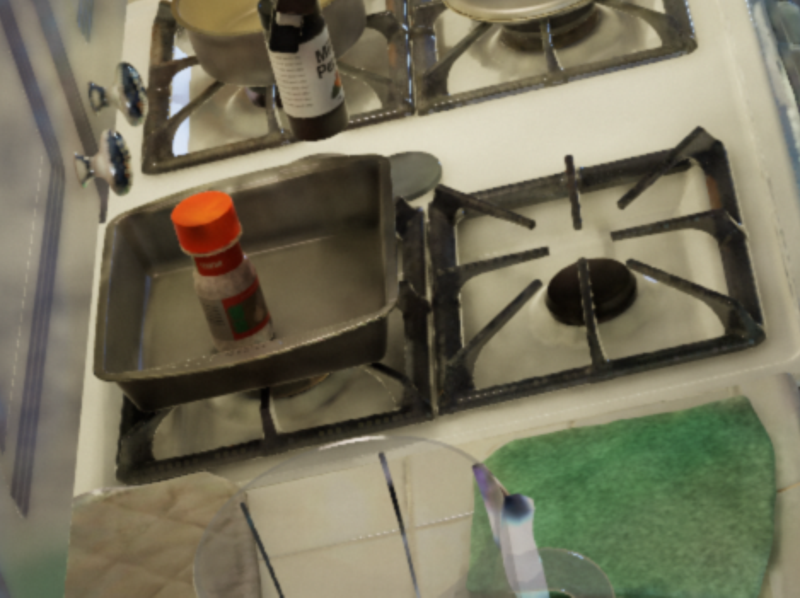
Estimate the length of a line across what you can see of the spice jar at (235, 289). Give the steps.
Actual size: about 4.3 cm
Opposite edges: (199, 302), (258, 282)
Size in the image = sqrt((258 - 199)^2 + (302 - 282)^2) = 62 px
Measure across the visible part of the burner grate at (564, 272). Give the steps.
Actual size: about 23.2 cm
Opposite edges: (431, 302), (746, 232)
Size in the image = sqrt((746 - 431)^2 + (302 - 232)^2) = 323 px
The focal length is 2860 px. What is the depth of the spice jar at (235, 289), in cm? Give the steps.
Distance = focal length * actual size / size in the image = 2860 * 4.3 / 62 = 198.4 cm
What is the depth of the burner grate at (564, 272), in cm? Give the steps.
Distance = focal length * actual size / size in the image = 2860 * 23.2 / 323 = 205.4 cm
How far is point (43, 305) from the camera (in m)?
1.17
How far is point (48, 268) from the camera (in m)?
1.20
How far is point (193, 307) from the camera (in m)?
2.09
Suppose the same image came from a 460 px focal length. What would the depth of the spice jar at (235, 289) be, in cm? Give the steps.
Distance = focal length * actual size / size in the image = 460 * 4.3 / 62 = 31.9 cm
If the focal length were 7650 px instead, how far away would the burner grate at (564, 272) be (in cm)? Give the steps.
Distance = focal length * actual size / size in the image = 7650 * 23.2 / 323 = 549.5 cm
